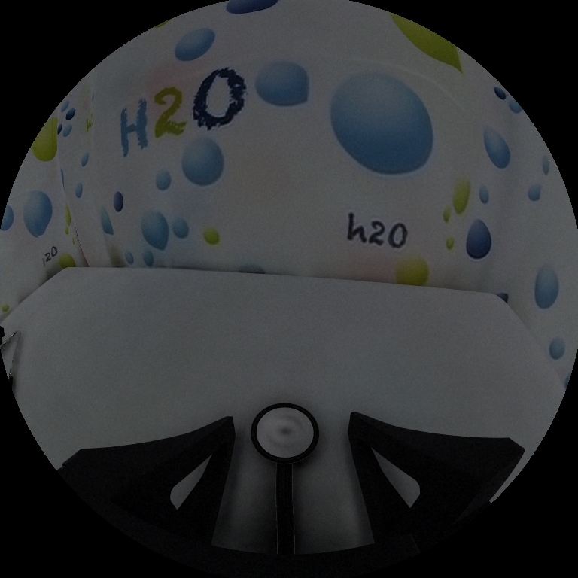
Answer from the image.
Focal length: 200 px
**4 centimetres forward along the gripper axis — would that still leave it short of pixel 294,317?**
Yes.

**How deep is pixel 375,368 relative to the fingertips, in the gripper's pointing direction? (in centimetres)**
5.0 centimetres ahead.

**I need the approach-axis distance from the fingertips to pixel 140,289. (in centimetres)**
Approx. 14.1 centimetres.

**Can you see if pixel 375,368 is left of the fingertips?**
No.

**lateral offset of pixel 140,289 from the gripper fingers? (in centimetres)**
Roughly 20.2 centimetres to the left for pixel 140,289.

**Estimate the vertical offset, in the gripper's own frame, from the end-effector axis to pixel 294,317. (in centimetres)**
It's 4.1 centimetres up.

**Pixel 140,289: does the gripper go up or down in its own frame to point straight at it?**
The gripper should go up.

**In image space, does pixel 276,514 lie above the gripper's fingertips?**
No.

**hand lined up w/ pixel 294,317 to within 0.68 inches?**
No.

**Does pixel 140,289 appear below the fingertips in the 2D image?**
No.

